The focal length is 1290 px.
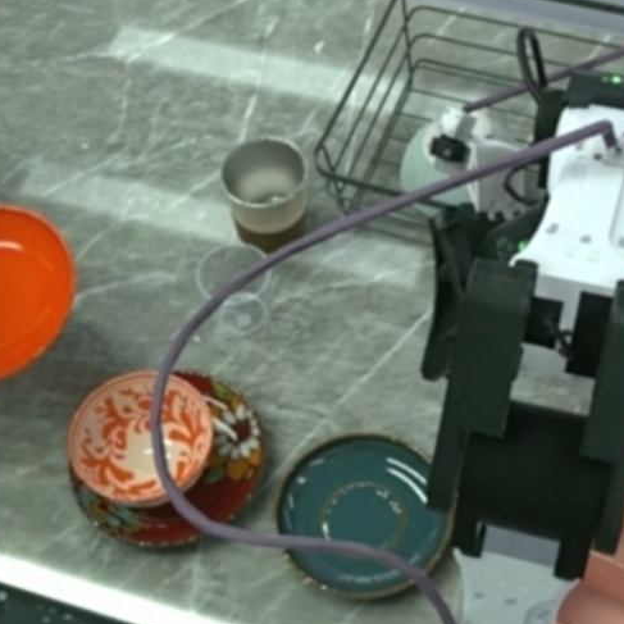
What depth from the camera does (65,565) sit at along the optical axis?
1.023 meters

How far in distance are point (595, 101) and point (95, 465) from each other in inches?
20.03

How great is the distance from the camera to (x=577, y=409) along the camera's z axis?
41.80 inches

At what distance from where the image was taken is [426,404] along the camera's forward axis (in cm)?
107.6

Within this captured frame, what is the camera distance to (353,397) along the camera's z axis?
108.6 centimetres

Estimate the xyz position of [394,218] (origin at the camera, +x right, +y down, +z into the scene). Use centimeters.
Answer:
(7.3, -8.3, 115.3)

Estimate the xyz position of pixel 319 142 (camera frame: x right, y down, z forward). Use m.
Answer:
(0.007, -0.141, 1.089)

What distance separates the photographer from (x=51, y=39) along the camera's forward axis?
4.427 feet

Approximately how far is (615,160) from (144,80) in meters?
0.732

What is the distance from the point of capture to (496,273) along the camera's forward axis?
0.581 m

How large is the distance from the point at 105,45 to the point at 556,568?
2.927ft

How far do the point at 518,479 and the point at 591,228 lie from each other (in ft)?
0.422

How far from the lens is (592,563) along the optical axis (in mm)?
933

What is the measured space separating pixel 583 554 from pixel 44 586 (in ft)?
1.804

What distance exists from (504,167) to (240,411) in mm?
462

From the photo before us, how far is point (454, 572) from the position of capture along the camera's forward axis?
0.993 meters

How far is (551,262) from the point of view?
59.6cm

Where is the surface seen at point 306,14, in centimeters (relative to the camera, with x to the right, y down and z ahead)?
(-0.5, -30.4, 133.8)
